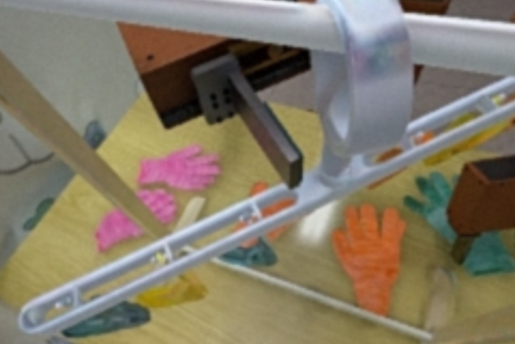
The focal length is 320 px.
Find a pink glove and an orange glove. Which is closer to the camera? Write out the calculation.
Pink glove: at (183, 177), depth ≈ 63.4 cm
Orange glove: at (380, 267), depth ≈ 50.1 cm
Comparison: 50.1 < 63.4
Closer to the camera: orange glove
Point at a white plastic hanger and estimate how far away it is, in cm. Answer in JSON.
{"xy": [376, 54], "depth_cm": 9.3}
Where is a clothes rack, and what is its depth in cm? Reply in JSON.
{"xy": [222, 18], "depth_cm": 11.8}
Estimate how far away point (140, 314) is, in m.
0.225
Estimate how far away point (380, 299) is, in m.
0.480
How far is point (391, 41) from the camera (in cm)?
9.2
